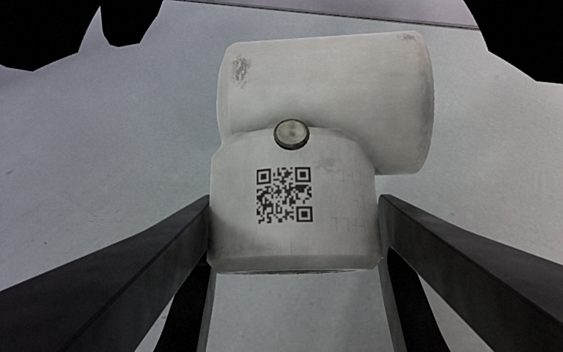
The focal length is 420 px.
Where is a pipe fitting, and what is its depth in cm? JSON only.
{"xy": [316, 100], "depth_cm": 8.8}
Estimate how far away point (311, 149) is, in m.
0.083
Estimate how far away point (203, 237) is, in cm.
8.9
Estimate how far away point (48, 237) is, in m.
0.253
